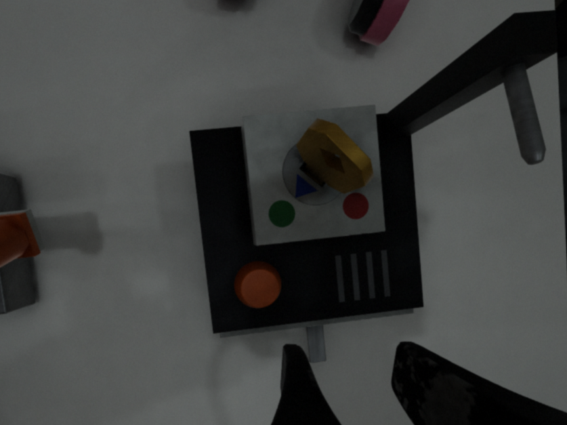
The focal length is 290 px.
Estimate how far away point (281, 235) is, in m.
0.129
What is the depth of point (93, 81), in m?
0.187
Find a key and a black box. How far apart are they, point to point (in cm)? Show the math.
Key: at (325, 167), depth: about 11.1 cm
Black box: at (249, 222), depth: about 14.1 cm
Difference in the image plane: about 3.4 cm
Depth difference = 14.1 - 11.1 = 3.0 cm
Total distance = sqrt(difference in the image plane^2 + depth difference^2) = sqrt(3.4^2 + 3.0^2) = 4.5 cm
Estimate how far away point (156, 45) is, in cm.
18.8
